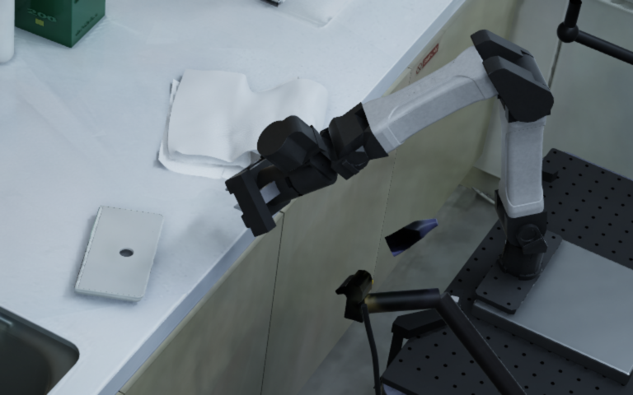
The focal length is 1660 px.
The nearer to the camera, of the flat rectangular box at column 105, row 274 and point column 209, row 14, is the flat rectangular box at column 105, row 274.
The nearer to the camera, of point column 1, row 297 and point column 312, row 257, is point column 1, row 297.
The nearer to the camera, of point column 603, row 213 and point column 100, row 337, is point column 100, row 337.
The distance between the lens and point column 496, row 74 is 2.26 meters.
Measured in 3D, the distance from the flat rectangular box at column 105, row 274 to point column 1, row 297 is 0.15 meters.
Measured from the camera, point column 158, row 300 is 2.41 meters away.
